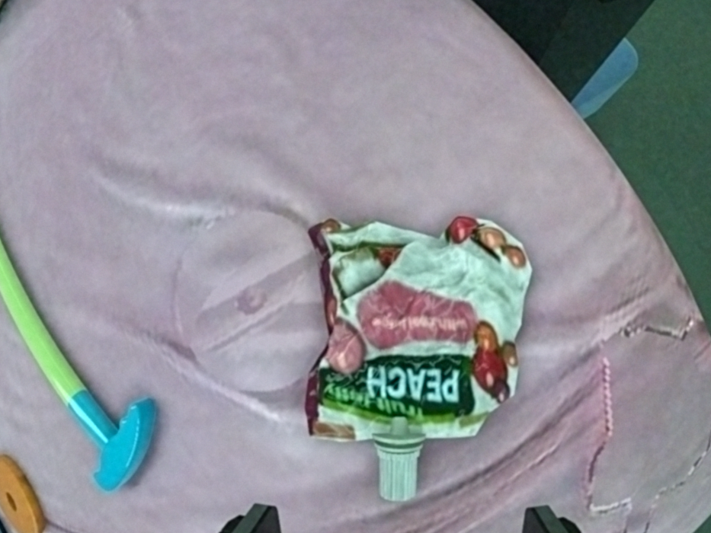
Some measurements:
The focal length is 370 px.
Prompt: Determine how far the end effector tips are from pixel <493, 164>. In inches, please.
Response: About 6.4 in.

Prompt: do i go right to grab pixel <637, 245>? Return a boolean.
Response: True

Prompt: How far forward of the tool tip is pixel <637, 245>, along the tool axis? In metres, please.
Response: About 0.060 m.

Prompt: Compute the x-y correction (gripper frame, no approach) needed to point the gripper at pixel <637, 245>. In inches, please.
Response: Right: 4.9 in / up: 4.2 in.

